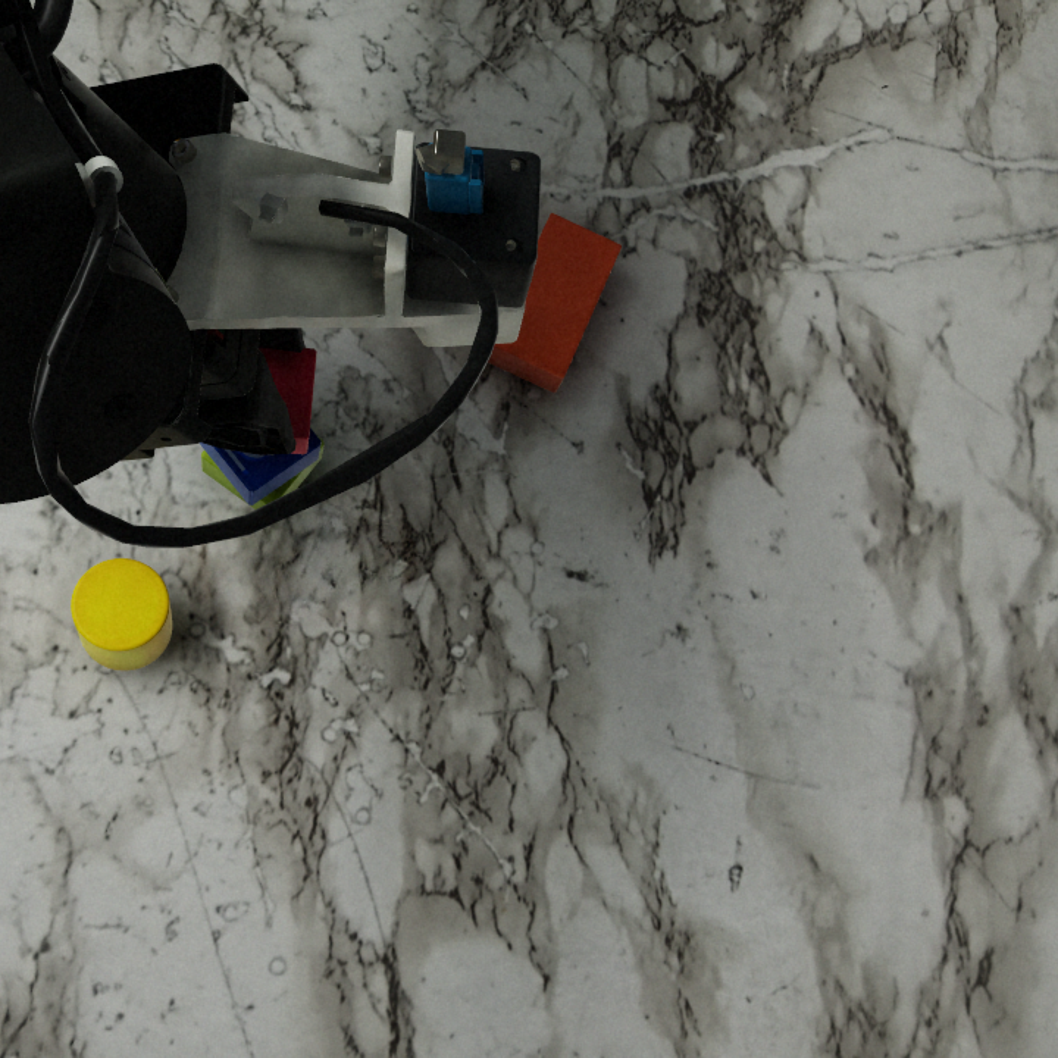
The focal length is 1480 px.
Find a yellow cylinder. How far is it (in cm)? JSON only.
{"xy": [130, 612], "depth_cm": 45.9}
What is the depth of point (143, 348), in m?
0.266
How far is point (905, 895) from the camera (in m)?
0.509
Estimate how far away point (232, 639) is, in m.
0.494
